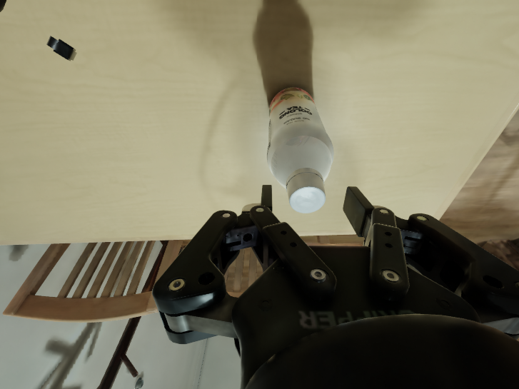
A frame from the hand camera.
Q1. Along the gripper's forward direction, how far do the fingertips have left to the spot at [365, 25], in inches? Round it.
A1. It's 7 in.

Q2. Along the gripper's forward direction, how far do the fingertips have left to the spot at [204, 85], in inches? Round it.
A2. It's 7 in.

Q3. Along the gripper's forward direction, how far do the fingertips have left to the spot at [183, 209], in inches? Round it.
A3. It's 10 in.

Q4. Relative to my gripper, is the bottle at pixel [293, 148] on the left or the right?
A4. I'd say left.

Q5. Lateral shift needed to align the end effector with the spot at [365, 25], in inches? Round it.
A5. Around 3 in right.

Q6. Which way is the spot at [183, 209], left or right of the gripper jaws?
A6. Easy: left.

